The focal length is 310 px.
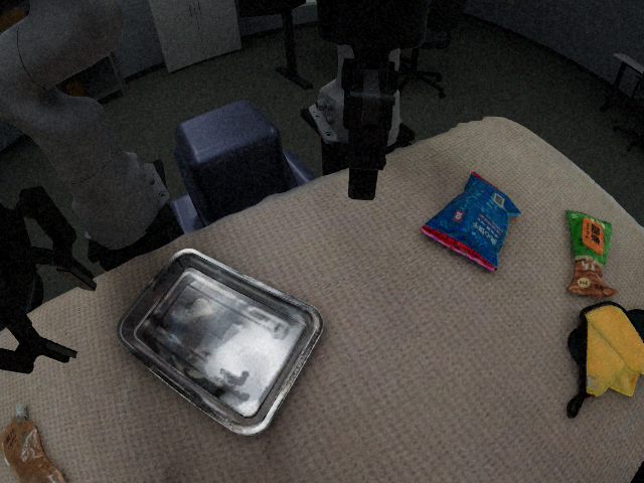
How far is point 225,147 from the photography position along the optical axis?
583 mm

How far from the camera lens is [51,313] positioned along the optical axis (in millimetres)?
388

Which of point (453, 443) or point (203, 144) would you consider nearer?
point (453, 443)

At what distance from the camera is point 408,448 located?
0.929 feet

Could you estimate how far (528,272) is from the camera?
0.410 meters

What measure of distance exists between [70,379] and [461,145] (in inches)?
32.54

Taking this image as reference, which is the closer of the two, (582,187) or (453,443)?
(453,443)

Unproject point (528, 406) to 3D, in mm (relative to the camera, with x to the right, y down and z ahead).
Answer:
(255, 203, 293)

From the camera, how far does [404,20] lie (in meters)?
0.150

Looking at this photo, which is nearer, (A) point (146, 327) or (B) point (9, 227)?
(B) point (9, 227)

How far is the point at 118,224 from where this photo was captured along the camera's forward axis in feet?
1.414

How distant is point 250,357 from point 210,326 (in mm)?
70

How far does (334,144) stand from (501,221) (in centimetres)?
33.5

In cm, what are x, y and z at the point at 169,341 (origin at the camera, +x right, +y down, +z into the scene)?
(-20.1, 13.2, 36.8)

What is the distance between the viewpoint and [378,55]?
165mm

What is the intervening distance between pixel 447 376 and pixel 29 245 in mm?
429

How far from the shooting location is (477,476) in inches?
9.90
